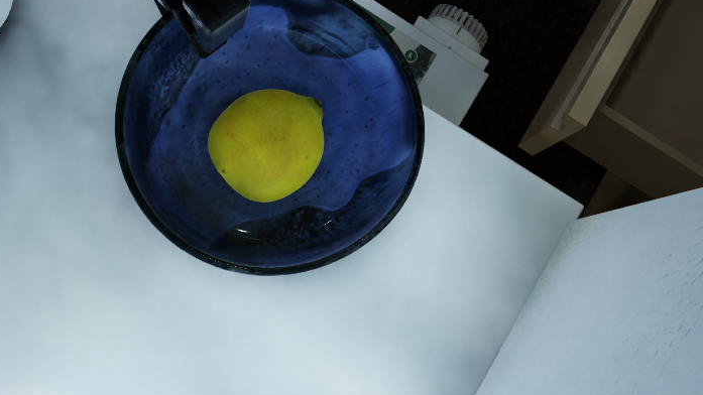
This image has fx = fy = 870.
1. Measure the width of the yellow fruit located at (256, 141) from the image. Use cm. Reply in plain English.
7.0 centimetres, roughly.
2. which is nearer, the thermostat knob located at (452, 15) or the yellow fruit located at (256, 141)
Reply in plain English.
The nearer one is the yellow fruit.
